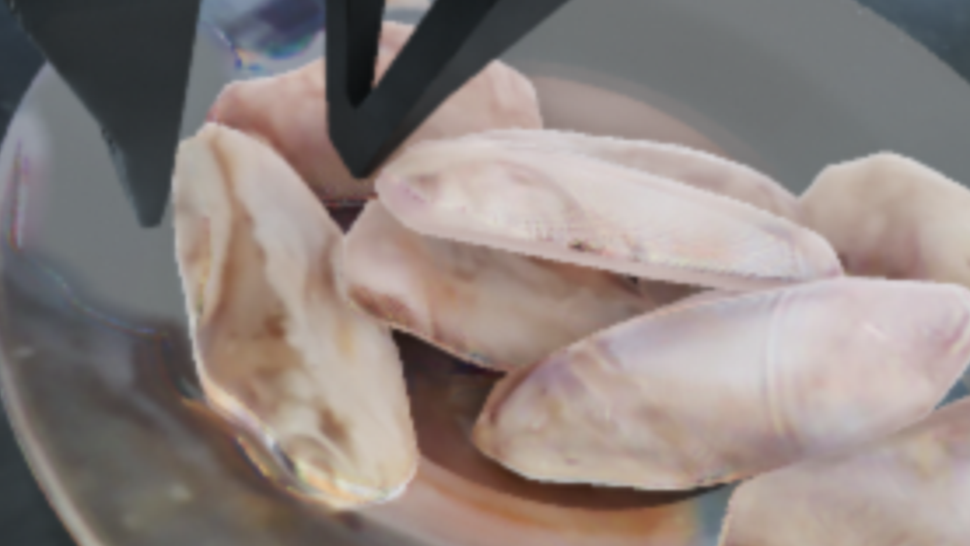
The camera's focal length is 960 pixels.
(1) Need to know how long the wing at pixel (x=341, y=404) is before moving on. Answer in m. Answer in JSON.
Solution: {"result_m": 0.077}
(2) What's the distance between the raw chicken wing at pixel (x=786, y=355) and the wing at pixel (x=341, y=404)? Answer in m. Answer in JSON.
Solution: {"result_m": 0.079}
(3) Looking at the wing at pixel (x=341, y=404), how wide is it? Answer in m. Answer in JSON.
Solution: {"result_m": 0.029}
